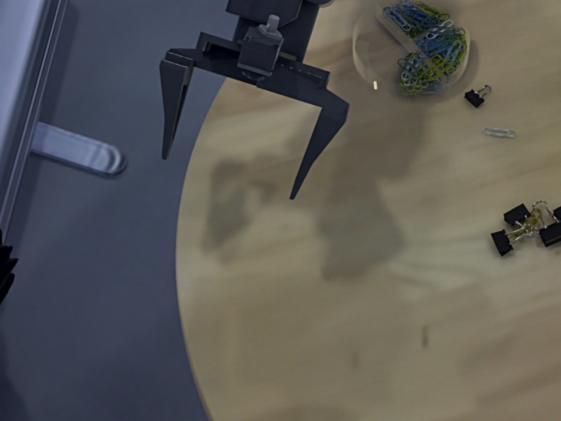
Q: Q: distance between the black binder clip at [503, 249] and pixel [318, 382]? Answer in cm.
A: approx. 19 centimeters
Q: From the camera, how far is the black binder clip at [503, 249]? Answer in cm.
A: approx. 151 centimeters
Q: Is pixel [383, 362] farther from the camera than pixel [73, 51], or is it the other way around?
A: pixel [73, 51]
